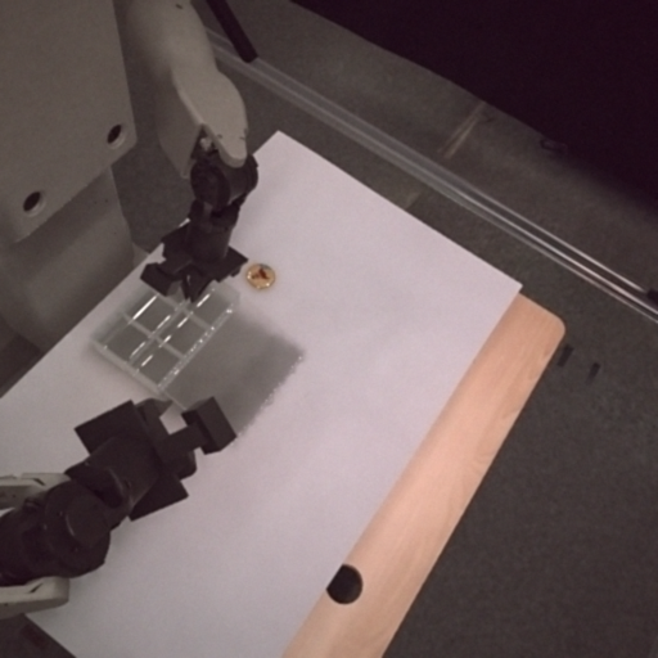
> The yellow round cartoon badge @ (256, 278) to the spot at (424, 609), how far?
0.853 m or so.
> please estimate depth for the spot at (424, 609)
The depth is 1.415 m.
> Which is the closer of the two, the spot at (298, 188) or the spot at (392, 508)?
the spot at (392, 508)
> dist the spot at (156, 487) to the spot at (298, 188)?
The distance is about 0.643 m.
> Guess how far the yellow round cartoon badge @ (256, 278) is from the lens.
Its depth is about 1.008 m.
